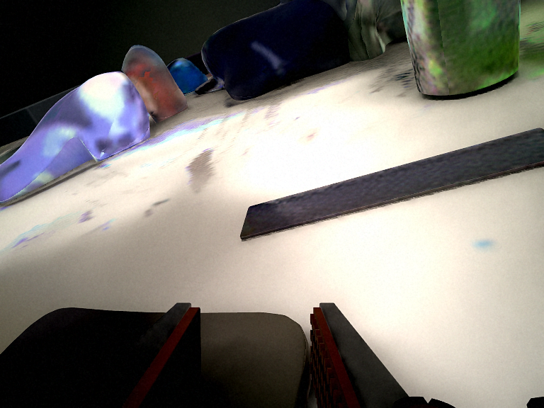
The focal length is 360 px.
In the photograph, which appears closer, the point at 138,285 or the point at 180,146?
the point at 138,285

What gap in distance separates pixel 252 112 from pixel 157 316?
1.026ft

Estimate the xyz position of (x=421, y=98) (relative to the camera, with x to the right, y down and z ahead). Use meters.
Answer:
(0.113, -0.080, 0.273)

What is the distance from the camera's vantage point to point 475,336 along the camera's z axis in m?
0.104

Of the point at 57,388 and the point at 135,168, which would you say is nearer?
the point at 57,388

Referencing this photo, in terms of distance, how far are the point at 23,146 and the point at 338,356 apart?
1.959ft

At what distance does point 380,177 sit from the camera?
192mm

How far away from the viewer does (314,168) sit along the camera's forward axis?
236 millimetres

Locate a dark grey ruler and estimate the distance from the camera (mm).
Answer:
[502, 156], 169 mm

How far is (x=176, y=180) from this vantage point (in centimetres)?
31.2

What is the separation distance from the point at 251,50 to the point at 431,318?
0.421 metres

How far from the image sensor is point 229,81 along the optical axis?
52.1 centimetres

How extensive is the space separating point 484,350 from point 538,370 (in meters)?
0.012

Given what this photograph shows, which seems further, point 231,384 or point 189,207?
point 189,207

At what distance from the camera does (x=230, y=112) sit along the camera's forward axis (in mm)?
456

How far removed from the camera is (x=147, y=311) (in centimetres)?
16.9

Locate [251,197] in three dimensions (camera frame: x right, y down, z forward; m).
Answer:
(-0.013, -0.004, 0.231)

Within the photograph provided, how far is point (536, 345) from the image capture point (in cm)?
9.7
